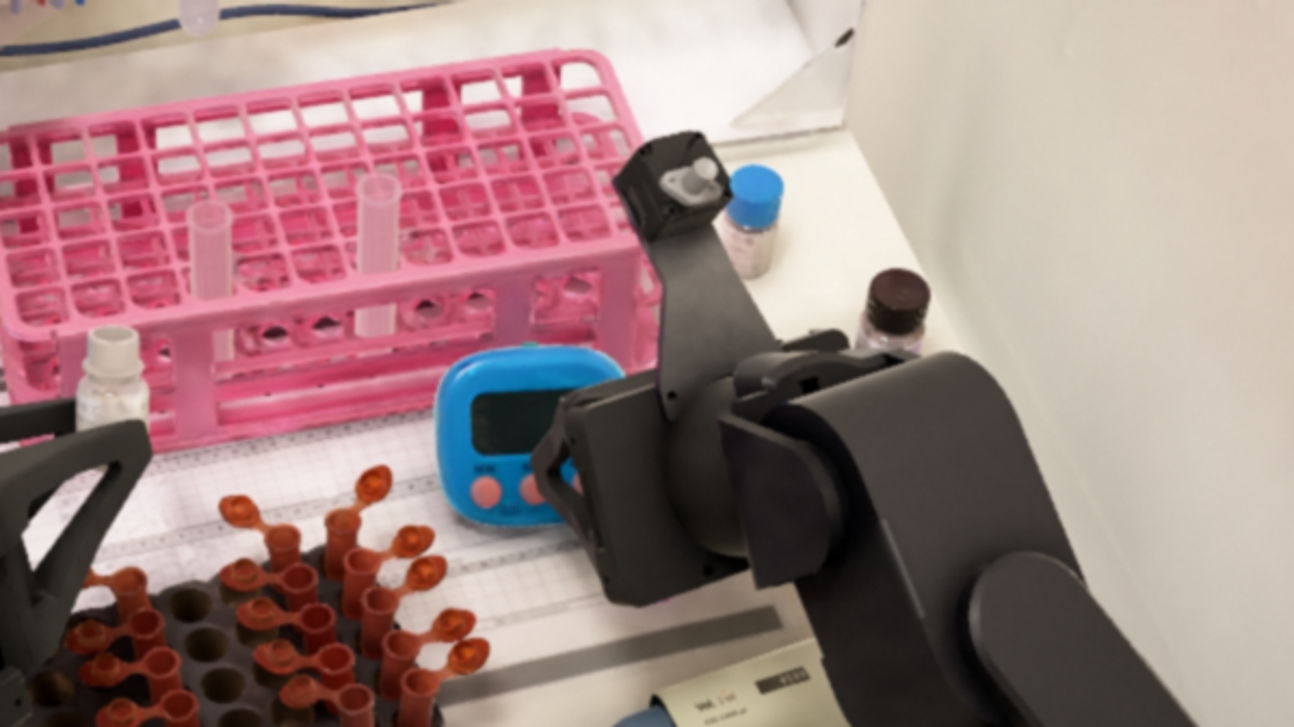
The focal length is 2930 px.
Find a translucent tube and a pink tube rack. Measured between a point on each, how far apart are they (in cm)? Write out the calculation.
Translucent tube: pixel (371, 191), depth: about 103.3 cm
Pink tube rack: pixel (288, 230), depth: about 114.3 cm
Difference in the image plane: about 3.6 cm
Depth difference = 114.3 - 103.3 = 11.0 cm
Straight-line distance = sqrt(difference in the image plane^2 + depth difference^2) = sqrt(3.6^2 + 11.0^2) = 11.6 cm
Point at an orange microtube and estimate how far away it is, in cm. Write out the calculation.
Location: (427, 570)
Edges: (361, 641), (426, 556)
Size in pixels = sqrt((426 - 361)^2 + (641 - 556)^2) = 107 px
Actual size: about 3.6 cm
Distance from the camera = focal length * actual size / size in pixels = 2930 * 3.6 / 107 = 98.6 cm
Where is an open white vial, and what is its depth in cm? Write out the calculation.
Location: (107, 379)
Edges: (112, 324), (112, 421)
Size in pixels = 421 - 324 = 97 px
Actual size: about 3.1 cm
Distance from the camera = focal length * actual size / size in pixels = 2930 * 3.1 / 97 = 93.6 cm
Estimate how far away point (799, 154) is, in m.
1.19
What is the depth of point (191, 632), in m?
0.99
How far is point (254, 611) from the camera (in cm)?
97.2
